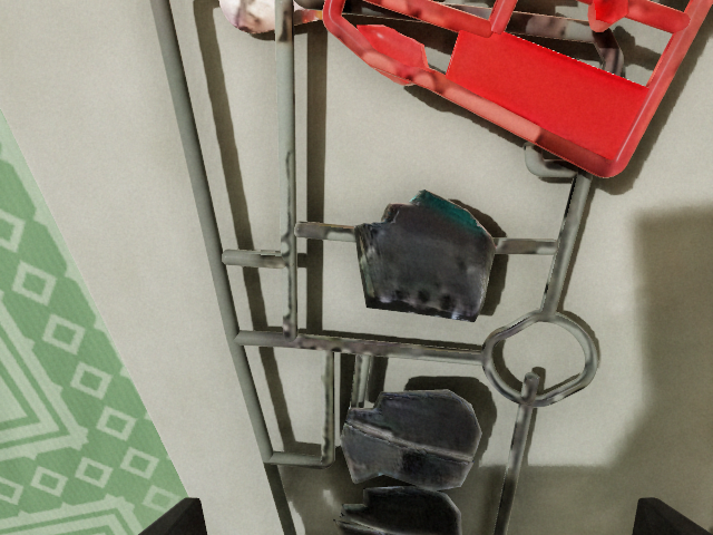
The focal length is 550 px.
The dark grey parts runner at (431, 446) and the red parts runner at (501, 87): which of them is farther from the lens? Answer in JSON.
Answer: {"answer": "dark grey parts runner"}
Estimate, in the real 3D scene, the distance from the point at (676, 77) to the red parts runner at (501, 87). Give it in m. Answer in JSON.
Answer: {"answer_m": 0.037}
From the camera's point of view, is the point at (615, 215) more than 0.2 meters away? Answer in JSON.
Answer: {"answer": false}
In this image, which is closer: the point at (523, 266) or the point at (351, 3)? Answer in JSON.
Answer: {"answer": "point at (351, 3)"}
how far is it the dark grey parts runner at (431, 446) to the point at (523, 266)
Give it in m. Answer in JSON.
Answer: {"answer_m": 0.040}
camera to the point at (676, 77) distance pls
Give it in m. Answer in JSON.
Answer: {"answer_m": 0.092}
